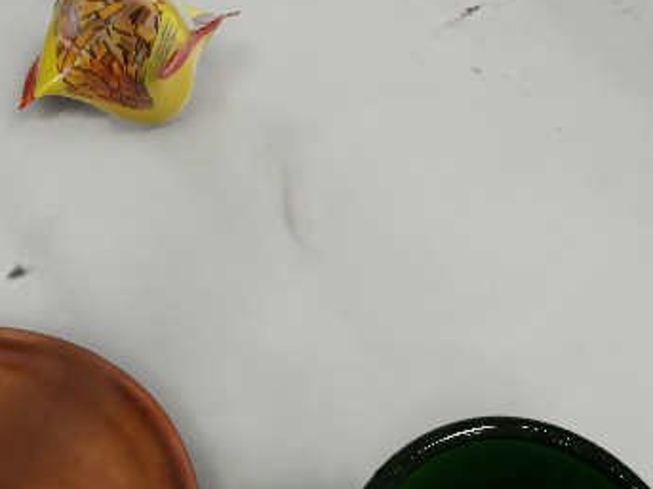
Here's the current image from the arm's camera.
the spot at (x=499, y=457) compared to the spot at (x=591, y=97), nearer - the spot at (x=499, y=457)
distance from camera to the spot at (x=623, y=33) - 45.2cm
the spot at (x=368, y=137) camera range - 33.8cm
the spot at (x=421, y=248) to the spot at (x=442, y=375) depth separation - 3.9cm
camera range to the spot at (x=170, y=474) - 20.0cm
